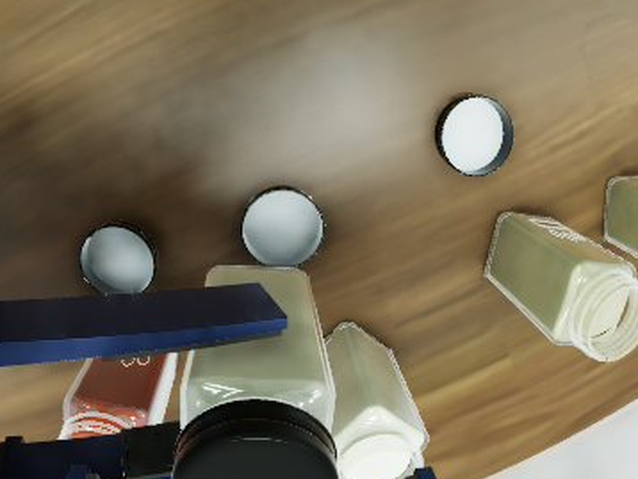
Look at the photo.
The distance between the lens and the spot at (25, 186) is 24 centimeters.
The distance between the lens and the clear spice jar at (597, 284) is 19 centimeters.
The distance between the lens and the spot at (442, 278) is 28 centimeters.
